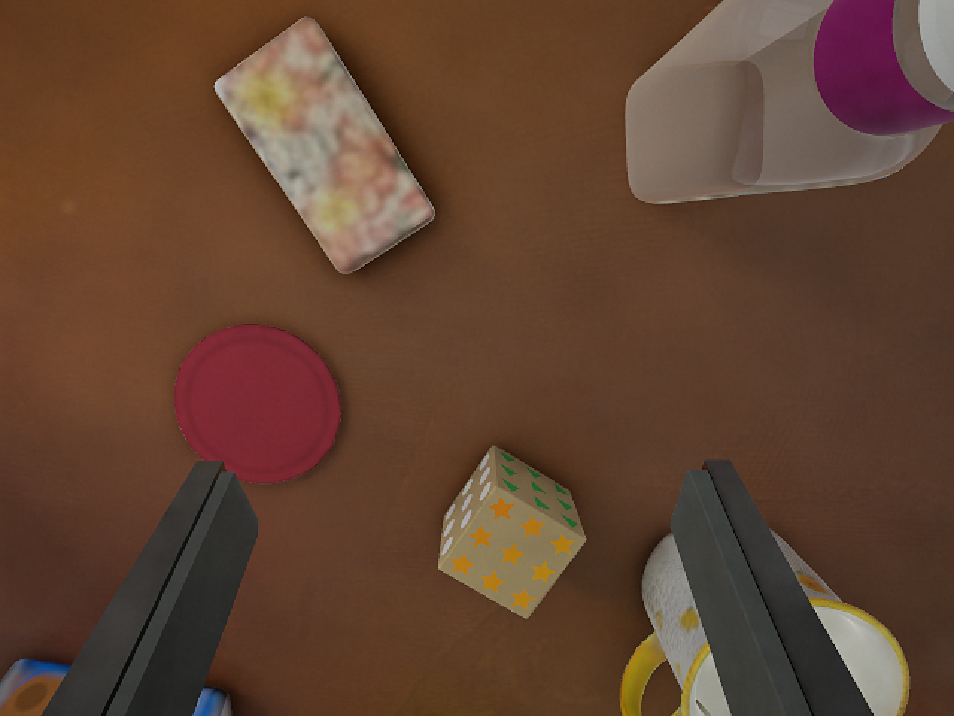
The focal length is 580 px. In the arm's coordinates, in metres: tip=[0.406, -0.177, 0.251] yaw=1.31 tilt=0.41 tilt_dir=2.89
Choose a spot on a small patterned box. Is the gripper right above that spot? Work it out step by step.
Small patterned box: at (374, 212)
Where the gripper would land: (473, 310)
Offset right in the image: about -0.047 m
Offset up in the image: about 0.049 m
Image right, in the arm's axes = (cos(yaw), sin(yaw)) = (cos(1.31), sin(1.31)) = (0.258, 0.966)
Image up, in the arm's axes = (-sin(yaw), cos(yaw)) = (-0.966, 0.258)
Move = offset right * image right + offset up * image up = -0.047 * (0.258, 0.966) + 0.049 * (-0.966, 0.258) = (-0.059, -0.033) m
Target = tip + move = (0.406, -0.177) + (-0.059, -0.033) = (0.347, -0.210) m
Distance to move = sqrt((-0.059)^2 + (-0.033)^2) = 0.068 m
Lined up (within 0.02 m)? 0.068 >= 0.02, so no
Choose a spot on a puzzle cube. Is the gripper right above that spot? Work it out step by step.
Puzzle cube: at (531, 540)
Where the gripper would land: (473, 310)
Offset right in the image: about 0.029 m
Offset up in the image: about -0.103 m
Image right, in the arm's axes = (cos(yaw), sin(yaw)) = (cos(1.31), sin(1.31)) = (0.258, 0.966)
Image up, in the arm's axes = (-sin(yaw), cos(yaw)) = (-0.966, 0.258)
Move = offset right * image right + offset up * image up = 0.029 * (0.258, 0.966) + (-0.103) * (-0.966, 0.258) = (0.107, 0.001) m
Target = tip + move = (0.406, -0.177) + (0.107, 0.001) = (0.513, -0.176) m
Distance to move = sqrt(0.107^2 + 0.001^2) = 0.107 m
Lined up (within 0.02 m)? 0.107 >= 0.02, so no
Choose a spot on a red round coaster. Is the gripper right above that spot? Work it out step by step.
Red round coaster: at (228, 390)
Where the gripper would land: (473, 310)
Offset right in the image: about -0.132 m
Offset up in the image: about -0.044 m
Image right, in the arm's axes = (cos(yaw), sin(yaw)) = (cos(1.31), sin(1.31)) = (0.258, 0.966)
Image up, in the arm's axes = (-sin(yaw), cos(yaw)) = (-0.966, 0.258)
Move = offset right * image right + offset up * image up = -0.132 * (0.258, 0.966) + (-0.044) * (-0.966, 0.258) = (0.008, -0.139) m
Target = tip + move = (0.406, -0.177) + (0.008, -0.139) = (0.414, -0.316) m
Distance to move = sqrt(0.008^2 + (-0.139)^2) = 0.139 m
Lined up (within 0.02 m)? 0.139 >= 0.02, so no
